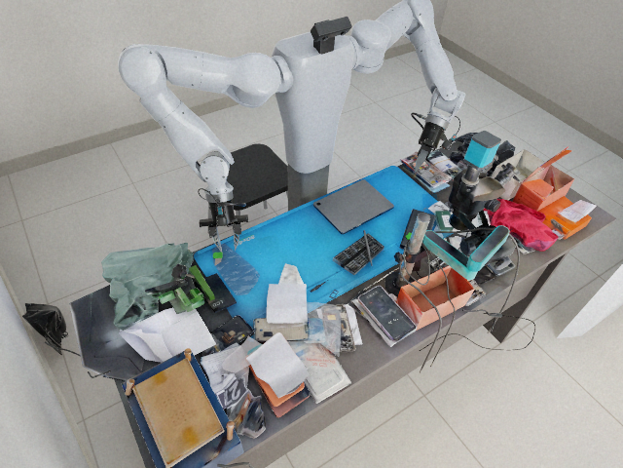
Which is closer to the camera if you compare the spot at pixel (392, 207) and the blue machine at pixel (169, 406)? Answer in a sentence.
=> Between the spot at pixel (392, 207) and the blue machine at pixel (169, 406), the one closer to the camera is the blue machine at pixel (169, 406).
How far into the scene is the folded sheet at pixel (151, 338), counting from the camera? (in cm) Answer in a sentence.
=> From the lens, the folded sheet at pixel (151, 338) is about 117 centimeters away.
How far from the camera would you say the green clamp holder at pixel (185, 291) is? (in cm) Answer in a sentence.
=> The scene depth at the green clamp holder at pixel (185, 291) is 127 centimeters.
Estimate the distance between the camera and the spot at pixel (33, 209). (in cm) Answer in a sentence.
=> The image puts the spot at pixel (33, 209) at a depth of 256 centimeters.
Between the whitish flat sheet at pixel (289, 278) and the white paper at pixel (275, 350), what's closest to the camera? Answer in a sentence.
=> Of the whitish flat sheet at pixel (289, 278) and the white paper at pixel (275, 350), nearest the camera position is the white paper.
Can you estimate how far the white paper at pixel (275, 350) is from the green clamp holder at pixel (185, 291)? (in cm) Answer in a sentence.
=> Measured point to point, the green clamp holder at pixel (185, 291) and the white paper at pixel (275, 350) are 33 centimeters apart.
